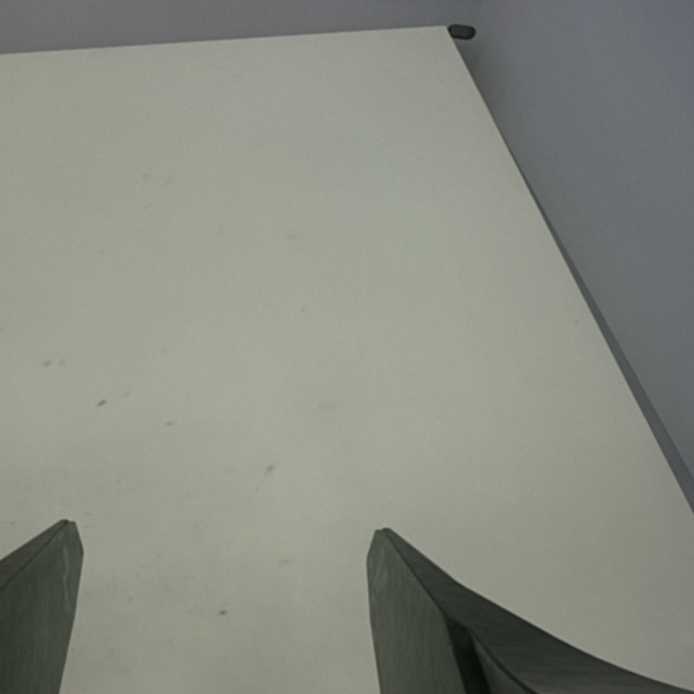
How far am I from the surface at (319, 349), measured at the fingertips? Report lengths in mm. Close to 319 millimetres.
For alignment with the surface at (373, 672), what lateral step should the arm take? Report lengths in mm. Best guess: 65 millimetres to the right.
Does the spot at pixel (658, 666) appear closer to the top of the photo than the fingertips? No.
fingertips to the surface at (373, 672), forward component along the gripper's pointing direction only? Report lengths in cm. 7.1 centimetres in the pointing direction.
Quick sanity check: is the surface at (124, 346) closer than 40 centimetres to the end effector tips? yes
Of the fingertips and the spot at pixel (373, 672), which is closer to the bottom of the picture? The spot at pixel (373, 672) is nearer the bottom of the picture than the fingertips.
